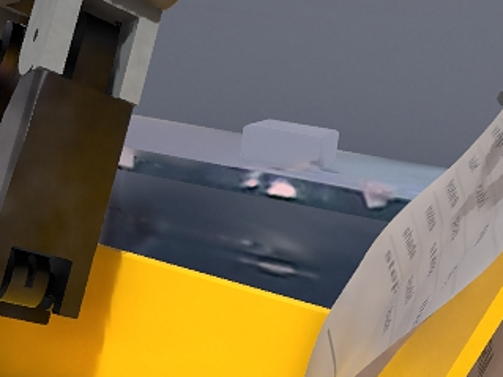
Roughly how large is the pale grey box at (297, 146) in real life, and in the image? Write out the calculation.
Real span ≈ 19.7 cm
Opposite edges: (242, 137), (335, 153)
Apparent span = √((335 − 242)² + (153 − 137)²) = 94 px
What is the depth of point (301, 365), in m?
0.28
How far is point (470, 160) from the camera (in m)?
0.24
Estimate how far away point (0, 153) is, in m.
0.25
